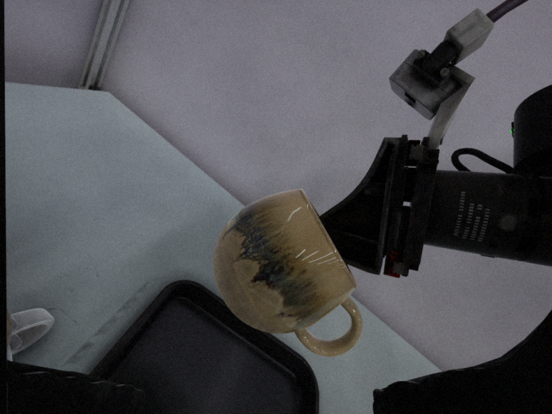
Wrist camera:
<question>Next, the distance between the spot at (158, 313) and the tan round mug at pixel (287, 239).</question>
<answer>9.0in.</answer>
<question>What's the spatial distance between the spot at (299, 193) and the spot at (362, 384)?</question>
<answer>16.3in.</answer>
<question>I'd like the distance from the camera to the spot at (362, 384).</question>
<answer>16.4in.</answer>
